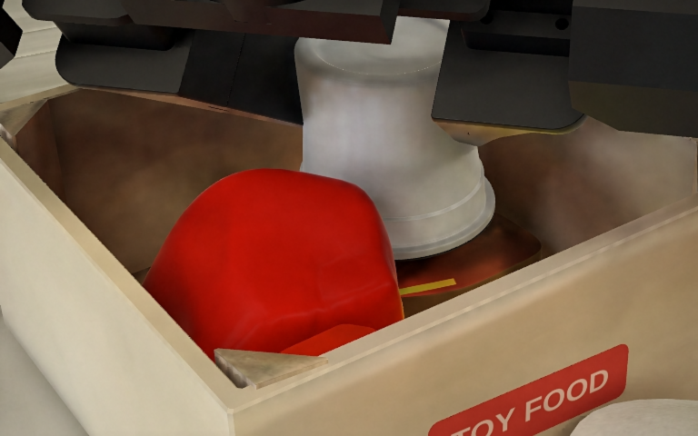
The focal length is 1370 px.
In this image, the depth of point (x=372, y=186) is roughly thirty-two centimetres.
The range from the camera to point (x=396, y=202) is thirty-two centimetres.
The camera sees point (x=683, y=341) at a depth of twenty-nine centimetres.
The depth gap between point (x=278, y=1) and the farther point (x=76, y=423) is nine centimetres.
